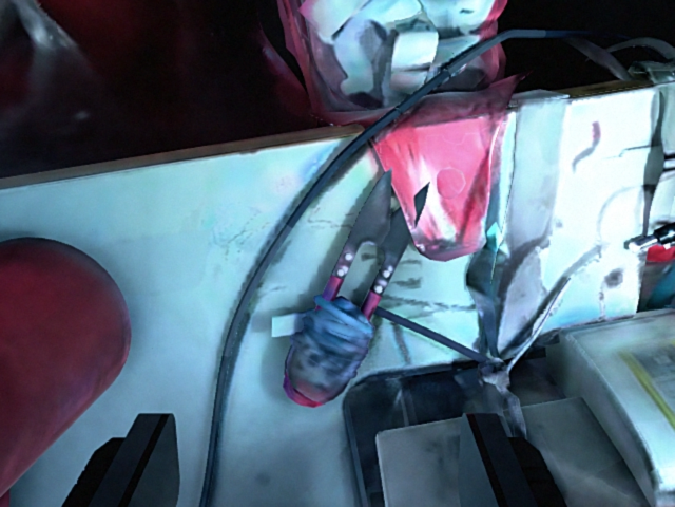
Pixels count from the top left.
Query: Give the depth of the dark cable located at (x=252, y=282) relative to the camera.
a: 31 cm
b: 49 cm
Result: a
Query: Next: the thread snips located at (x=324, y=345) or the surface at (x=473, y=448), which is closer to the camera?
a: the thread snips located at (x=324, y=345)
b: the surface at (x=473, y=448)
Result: b
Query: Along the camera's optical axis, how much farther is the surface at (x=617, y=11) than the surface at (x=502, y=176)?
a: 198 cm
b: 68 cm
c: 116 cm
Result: b
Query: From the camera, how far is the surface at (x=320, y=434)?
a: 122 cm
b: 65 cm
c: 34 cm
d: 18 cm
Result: c
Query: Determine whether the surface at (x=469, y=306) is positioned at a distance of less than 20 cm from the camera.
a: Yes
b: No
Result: b
